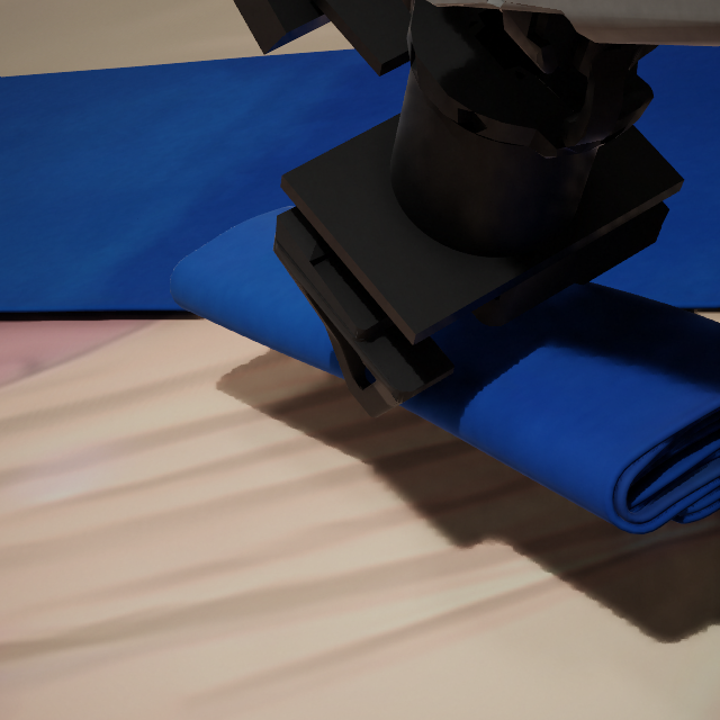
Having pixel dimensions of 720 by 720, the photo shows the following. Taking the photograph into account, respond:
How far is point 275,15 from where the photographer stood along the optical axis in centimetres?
67.1

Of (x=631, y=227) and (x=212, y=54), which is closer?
(x=631, y=227)

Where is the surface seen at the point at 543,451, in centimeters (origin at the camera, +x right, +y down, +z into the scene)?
(5.2, 2.6, 62.5)

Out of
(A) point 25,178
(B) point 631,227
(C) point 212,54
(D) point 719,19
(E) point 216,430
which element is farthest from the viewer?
(C) point 212,54

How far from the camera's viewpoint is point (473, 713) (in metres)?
0.65

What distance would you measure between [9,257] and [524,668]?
1.615 ft

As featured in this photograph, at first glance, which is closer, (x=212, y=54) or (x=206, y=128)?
(x=206, y=128)

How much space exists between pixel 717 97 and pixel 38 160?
384 millimetres

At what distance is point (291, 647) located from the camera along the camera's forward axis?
70.1 centimetres

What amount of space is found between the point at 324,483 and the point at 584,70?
276mm

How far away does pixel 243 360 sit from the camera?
2.997 feet

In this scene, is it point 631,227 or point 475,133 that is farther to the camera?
point 631,227

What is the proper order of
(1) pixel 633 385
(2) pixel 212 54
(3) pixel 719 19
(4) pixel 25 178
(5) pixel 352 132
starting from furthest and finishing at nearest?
(2) pixel 212 54, (4) pixel 25 178, (5) pixel 352 132, (1) pixel 633 385, (3) pixel 719 19

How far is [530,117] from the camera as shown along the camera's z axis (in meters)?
0.58

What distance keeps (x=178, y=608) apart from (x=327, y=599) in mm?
54

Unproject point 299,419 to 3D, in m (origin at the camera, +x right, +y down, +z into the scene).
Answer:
(-0.023, 0.023, 0.847)

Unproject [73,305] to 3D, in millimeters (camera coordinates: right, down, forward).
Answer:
(-129, -25, 998)

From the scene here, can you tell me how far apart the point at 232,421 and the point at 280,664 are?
184 millimetres

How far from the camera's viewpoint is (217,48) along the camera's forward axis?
131.5 centimetres

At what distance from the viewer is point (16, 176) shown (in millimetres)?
1182

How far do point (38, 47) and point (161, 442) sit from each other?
612 mm

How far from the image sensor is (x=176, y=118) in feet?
3.92

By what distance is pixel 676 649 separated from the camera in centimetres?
65.0
